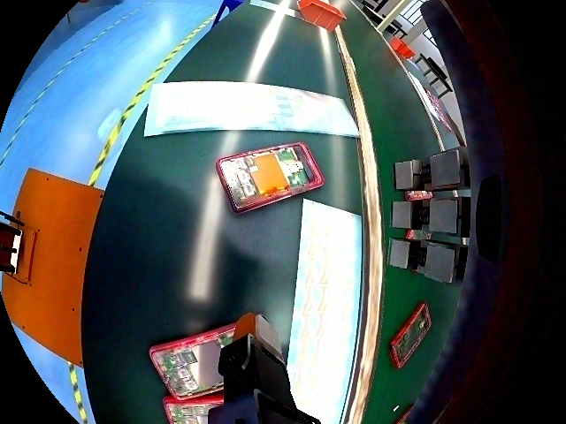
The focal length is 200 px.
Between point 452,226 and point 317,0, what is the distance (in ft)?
2.753

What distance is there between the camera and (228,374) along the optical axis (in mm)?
68

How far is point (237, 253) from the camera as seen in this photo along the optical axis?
0.195 m

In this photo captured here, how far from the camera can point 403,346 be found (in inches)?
9.37

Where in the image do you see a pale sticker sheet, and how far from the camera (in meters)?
(336, 253), 0.237 meters

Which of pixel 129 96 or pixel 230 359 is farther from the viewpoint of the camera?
pixel 129 96

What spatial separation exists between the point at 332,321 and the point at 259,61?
1.389 feet

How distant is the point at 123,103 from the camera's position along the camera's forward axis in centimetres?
81.3

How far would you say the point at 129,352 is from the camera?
12.2 centimetres

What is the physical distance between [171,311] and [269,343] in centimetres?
11.3

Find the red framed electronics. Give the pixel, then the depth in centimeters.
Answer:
[399, 347], 23.6 centimeters

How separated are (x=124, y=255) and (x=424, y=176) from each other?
296mm

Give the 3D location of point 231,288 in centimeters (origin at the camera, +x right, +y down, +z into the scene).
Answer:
(-5.0, 7.4, 18.3)

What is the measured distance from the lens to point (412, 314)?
0.270m

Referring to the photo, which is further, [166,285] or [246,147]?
[246,147]

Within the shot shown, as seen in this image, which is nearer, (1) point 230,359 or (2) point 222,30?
(1) point 230,359

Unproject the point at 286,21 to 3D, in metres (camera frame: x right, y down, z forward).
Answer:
(0.009, -0.554, 0.403)

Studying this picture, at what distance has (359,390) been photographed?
0.195m

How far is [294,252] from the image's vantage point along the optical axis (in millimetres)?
219
